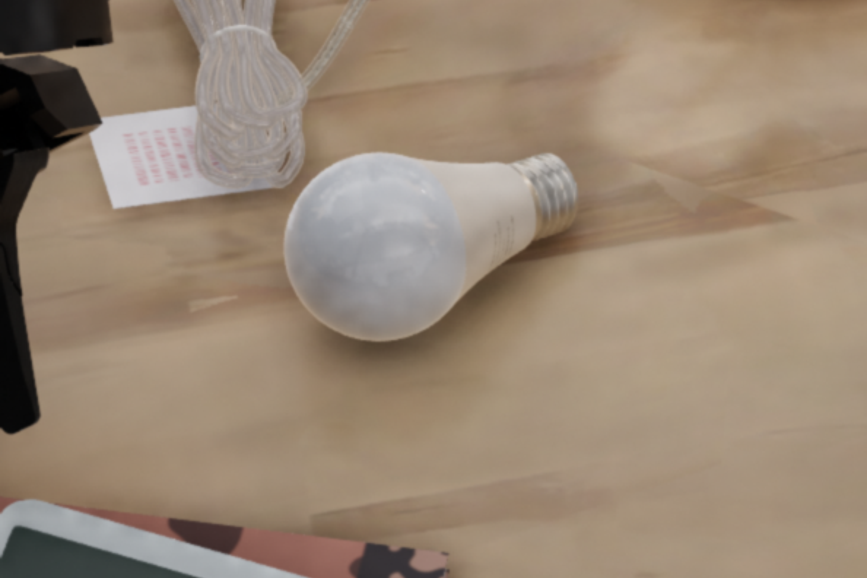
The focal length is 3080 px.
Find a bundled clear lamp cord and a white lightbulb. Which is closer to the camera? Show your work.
Bundled clear lamp cord: pixel (175, 140), depth ~ 104.7 cm
White lightbulb: pixel (371, 260), depth ~ 94.4 cm
Comparison: 94.4 < 104.7
Closer: white lightbulb
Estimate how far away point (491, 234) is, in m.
0.975
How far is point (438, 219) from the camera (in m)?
0.952
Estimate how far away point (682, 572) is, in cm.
92.1
